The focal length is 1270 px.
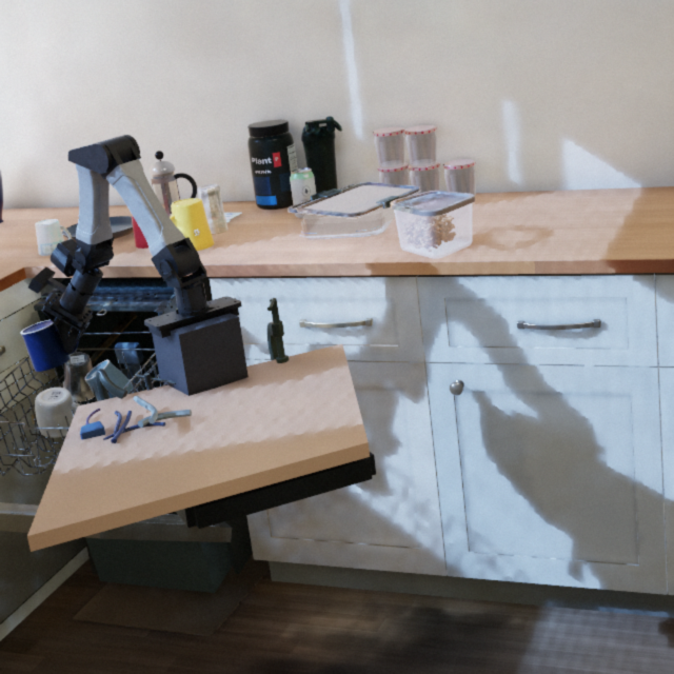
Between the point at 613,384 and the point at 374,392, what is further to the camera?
the point at 374,392

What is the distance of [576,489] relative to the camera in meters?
2.912

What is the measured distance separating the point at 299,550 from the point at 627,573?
832 millimetres

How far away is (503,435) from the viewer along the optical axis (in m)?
2.932

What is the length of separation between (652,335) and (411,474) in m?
0.690

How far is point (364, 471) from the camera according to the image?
7.517 feet

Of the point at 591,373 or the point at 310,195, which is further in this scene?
the point at 310,195

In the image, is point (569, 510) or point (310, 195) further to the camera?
point (310, 195)

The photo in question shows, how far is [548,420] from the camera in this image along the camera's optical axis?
9.446 feet

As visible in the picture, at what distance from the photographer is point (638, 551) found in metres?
2.905

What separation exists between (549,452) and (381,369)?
17.05 inches

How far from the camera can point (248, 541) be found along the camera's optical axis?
3.461m

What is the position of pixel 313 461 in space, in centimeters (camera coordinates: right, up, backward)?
(-4.1, -21.7, -220.0)

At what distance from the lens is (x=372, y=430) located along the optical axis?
10.023ft

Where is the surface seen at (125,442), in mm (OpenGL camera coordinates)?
(-396, -198, -2370)

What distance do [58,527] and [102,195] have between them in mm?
898

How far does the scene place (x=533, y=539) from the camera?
9.838ft
